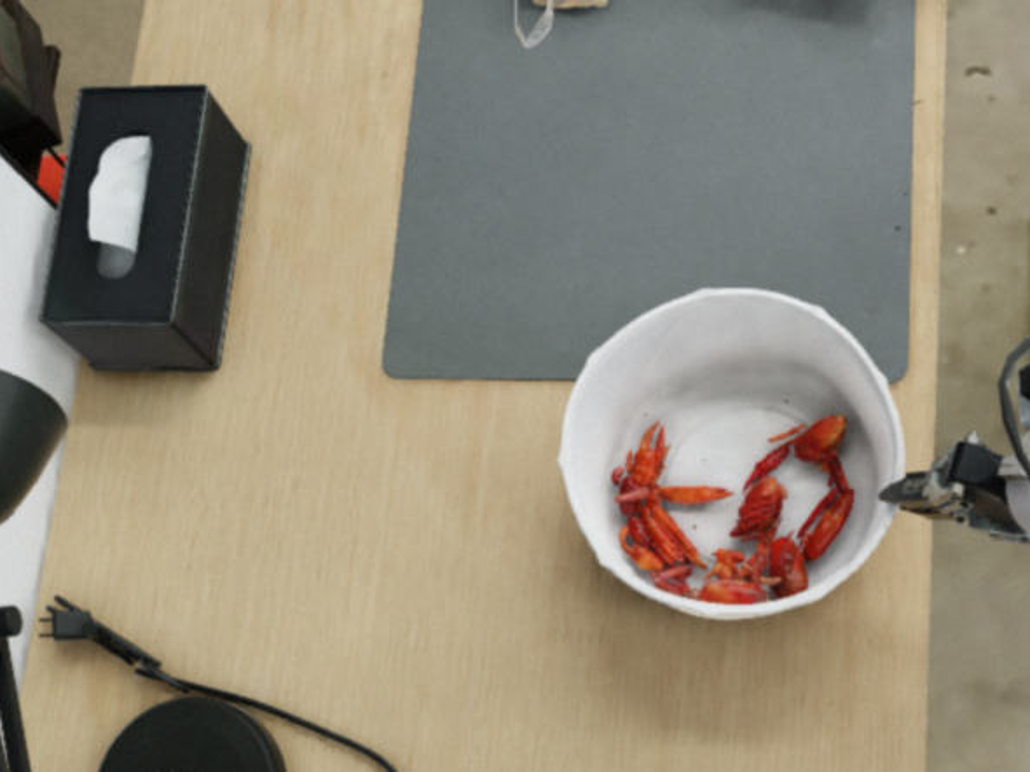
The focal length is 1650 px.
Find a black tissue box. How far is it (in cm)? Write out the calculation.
Position in the image: (116, 311)
Opposite edges: (125, 369), (165, 85)
Span in the image = sqrt((165 - 125)^2 + (369 - 85)^2) = 287 px
Real span: about 22.5 cm
Distance from the camera = focal length * real span / span in the image = 1650 * 22.5 / 287 = 129.4 cm
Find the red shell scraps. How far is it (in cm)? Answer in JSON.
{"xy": [763, 502], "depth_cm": 115.4}
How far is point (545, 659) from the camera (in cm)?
120.3
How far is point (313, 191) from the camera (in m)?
1.351
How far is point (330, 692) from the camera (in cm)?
122.5
